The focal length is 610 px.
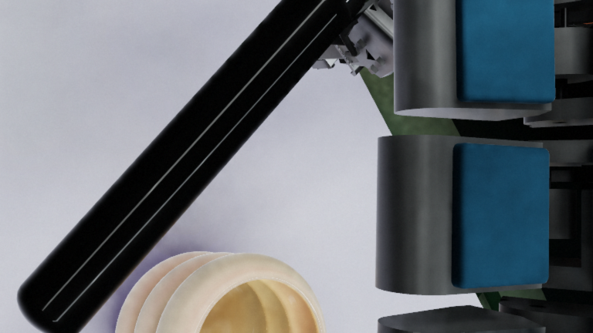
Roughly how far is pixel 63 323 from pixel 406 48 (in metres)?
0.071

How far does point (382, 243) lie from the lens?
0.096 metres

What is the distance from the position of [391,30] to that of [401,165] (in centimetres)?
13.2

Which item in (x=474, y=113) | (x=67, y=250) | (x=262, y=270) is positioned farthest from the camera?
(x=262, y=270)

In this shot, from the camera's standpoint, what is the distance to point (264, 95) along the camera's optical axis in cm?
9.9

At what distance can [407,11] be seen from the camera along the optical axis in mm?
106

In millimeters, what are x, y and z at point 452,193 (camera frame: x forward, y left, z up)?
(93, -24, -4)

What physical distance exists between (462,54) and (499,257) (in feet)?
0.112

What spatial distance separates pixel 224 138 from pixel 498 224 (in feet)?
0.147

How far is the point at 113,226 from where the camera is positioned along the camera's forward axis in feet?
0.299

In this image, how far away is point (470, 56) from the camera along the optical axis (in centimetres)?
10.2

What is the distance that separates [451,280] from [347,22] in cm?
4.7

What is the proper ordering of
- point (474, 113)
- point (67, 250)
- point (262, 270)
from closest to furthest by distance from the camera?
point (67, 250) < point (474, 113) < point (262, 270)

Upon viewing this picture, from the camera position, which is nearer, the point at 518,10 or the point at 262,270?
the point at 518,10

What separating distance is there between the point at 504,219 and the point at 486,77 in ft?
0.081

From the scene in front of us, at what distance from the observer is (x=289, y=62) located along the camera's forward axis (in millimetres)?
101

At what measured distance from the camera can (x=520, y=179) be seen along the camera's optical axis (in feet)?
0.314

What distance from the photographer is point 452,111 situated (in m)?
0.109

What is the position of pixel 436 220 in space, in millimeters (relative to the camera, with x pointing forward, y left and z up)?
(92, -21, -8)

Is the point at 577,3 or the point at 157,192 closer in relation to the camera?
the point at 157,192

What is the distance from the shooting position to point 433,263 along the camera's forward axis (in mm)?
92

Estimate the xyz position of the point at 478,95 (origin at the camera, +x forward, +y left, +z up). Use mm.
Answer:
(102, -31, 12)
